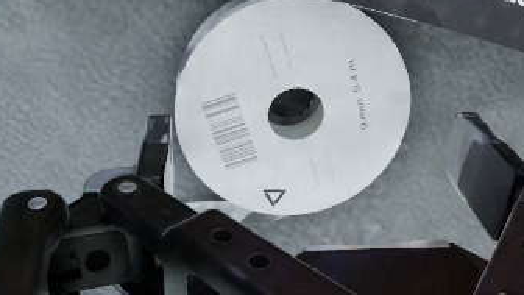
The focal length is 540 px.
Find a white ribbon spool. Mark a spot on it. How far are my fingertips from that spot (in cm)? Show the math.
Where the fingertips would meet: pixel (312, 123), depth ≈ 17.1 cm
White ribbon spool: pixel (240, 52), depth ≈ 17.5 cm
Ahead = object depth - fingertip depth = 17.5 - 17.1 = 0.4 cm
Right of the fingertips ≈ -2.3 cm
Down from the fingertips ≈ -2.3 cm
Total distance = sqrt(ahead^2 + right^2 + down^2) = sqrt(0.4^2 + (-2.3)^2 + (-2.3)^2) = 3.3 cm
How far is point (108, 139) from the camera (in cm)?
20.7
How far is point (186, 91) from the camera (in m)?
0.179
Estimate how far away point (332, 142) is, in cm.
19.0
